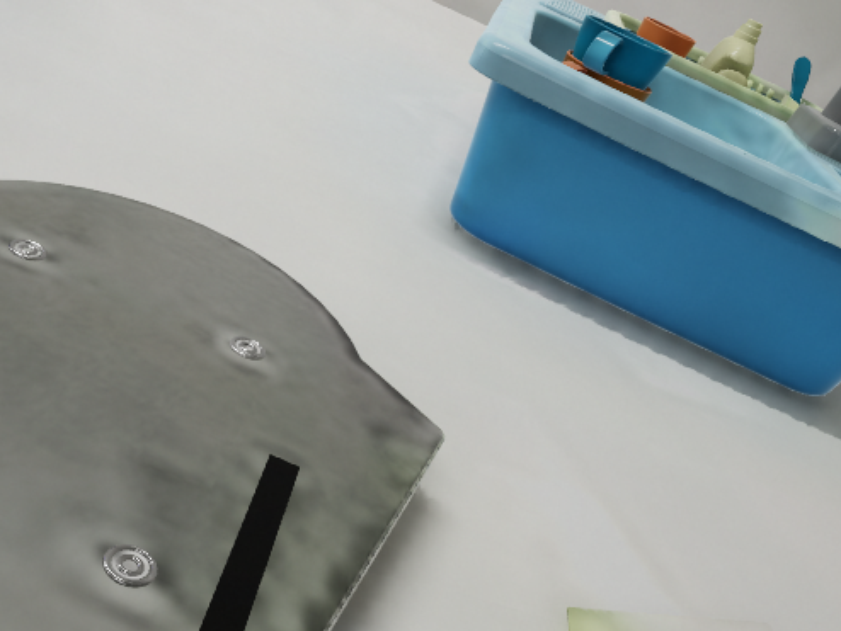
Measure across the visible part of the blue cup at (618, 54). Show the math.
Actual span: about 5.4 cm
Edge pixels: (579, 34), (658, 74)
Span in the image = sqrt((658 - 579)^2 + (74 - 34)^2) = 89 px
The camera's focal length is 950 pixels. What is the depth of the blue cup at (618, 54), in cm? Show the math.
Distance from the camera = focal length * actual span / span in the image = 950 * 5.4 / 89 = 57.6 cm
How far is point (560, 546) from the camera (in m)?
0.289
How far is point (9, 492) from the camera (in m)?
0.190
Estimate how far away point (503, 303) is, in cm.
43.8
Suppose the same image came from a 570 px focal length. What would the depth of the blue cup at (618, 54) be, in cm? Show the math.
Distance from the camera = focal length * actual span / span in the image = 570 * 5.4 / 89 = 34.6 cm
